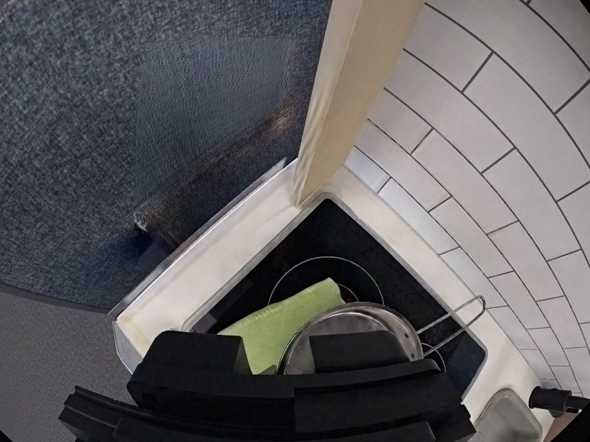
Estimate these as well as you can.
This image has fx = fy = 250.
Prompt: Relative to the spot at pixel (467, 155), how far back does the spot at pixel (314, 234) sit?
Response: 0.080 m

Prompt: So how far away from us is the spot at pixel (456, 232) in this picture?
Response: 0.200 m

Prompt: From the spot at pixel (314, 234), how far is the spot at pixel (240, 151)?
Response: 0.268 m

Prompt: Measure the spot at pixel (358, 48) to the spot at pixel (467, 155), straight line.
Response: 0.113 m

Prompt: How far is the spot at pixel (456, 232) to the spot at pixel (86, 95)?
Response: 0.358 m

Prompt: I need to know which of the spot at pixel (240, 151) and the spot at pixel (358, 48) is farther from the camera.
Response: The spot at pixel (240, 151)

